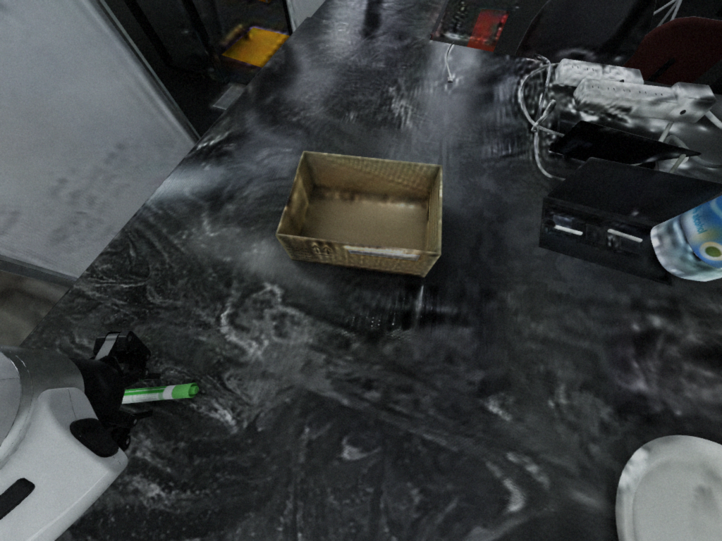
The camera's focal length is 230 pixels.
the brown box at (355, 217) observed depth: 429 millimetres
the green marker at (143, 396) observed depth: 308 millimetres
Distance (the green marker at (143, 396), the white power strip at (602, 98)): 1012 millimetres
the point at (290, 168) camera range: 479 millimetres
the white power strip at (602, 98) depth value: 517 millimetres
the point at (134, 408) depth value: 318 millimetres
